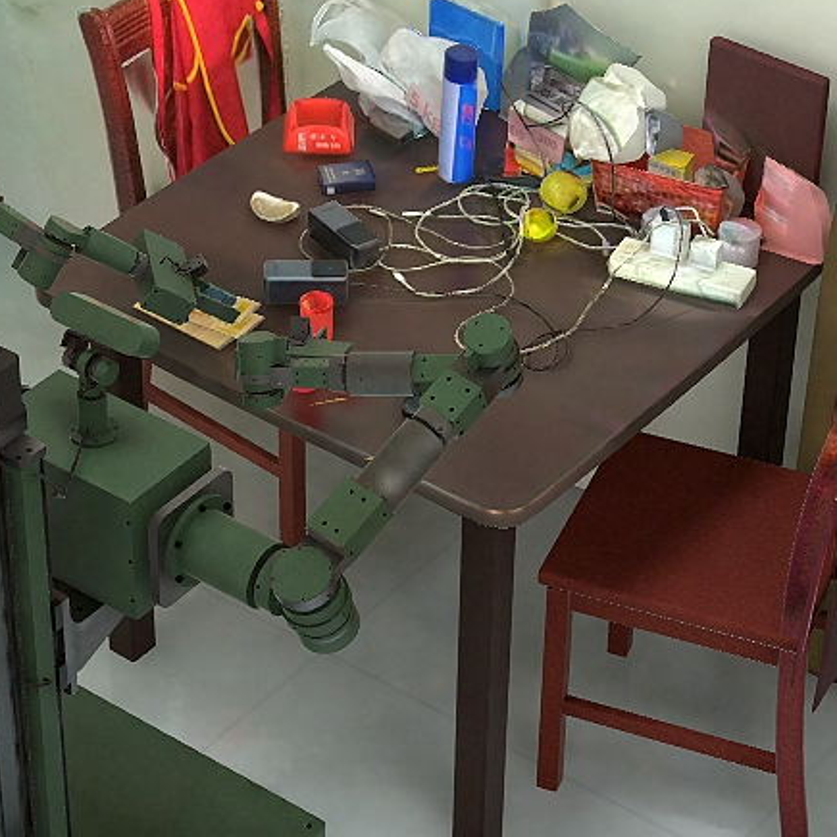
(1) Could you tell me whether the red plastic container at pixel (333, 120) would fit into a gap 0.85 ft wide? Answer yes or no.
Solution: yes
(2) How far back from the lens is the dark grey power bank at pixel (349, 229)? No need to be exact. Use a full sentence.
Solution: Seen from the camera, the dark grey power bank at pixel (349, 229) lies at a depth of 15 ft.
